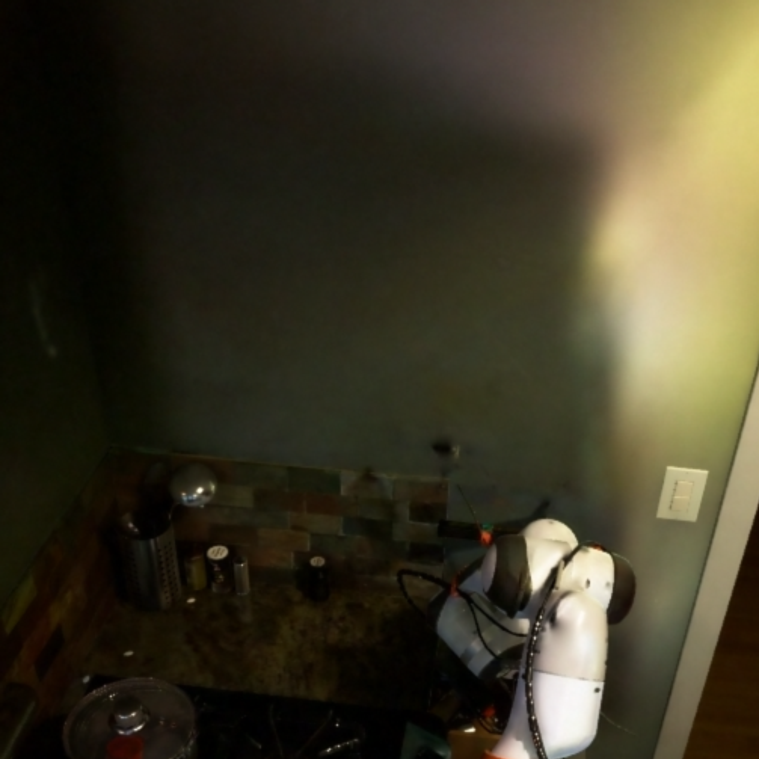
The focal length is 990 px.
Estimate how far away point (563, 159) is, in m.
1.477
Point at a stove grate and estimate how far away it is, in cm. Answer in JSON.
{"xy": [358, 750], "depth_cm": 163.5}
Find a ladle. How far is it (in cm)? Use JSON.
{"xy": [198, 491], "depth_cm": 178.2}
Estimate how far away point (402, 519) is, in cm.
188.7
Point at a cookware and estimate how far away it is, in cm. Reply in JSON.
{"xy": [101, 741], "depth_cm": 144.9}
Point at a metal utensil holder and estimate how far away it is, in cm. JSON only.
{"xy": [153, 559], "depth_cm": 183.8}
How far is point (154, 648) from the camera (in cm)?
183.7
